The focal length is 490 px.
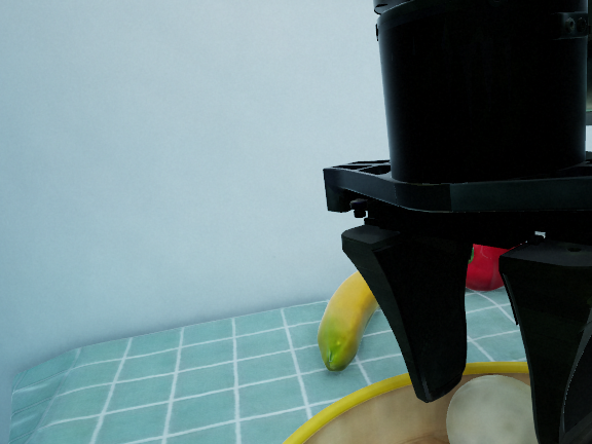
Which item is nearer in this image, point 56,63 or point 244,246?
point 56,63

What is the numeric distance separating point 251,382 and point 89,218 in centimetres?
21.0

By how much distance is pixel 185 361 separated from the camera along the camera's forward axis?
16.16 inches

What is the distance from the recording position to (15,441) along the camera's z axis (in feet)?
1.13

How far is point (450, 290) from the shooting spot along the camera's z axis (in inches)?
7.28

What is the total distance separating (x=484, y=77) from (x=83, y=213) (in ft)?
1.32

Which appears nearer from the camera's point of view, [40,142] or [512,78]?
[512,78]

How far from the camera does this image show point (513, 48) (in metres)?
0.12

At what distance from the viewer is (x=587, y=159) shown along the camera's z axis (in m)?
0.14

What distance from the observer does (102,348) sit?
448mm

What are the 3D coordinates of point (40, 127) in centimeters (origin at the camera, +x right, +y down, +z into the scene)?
(-21.3, -7.9, 42.2)

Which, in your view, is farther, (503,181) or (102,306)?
(102,306)

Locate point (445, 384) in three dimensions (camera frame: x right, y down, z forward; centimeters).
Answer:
(5.8, 6.3, 18.6)

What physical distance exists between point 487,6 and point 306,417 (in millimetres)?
276

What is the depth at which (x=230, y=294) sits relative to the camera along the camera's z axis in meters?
0.49

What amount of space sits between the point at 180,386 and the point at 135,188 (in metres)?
0.18

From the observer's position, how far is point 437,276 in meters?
0.18
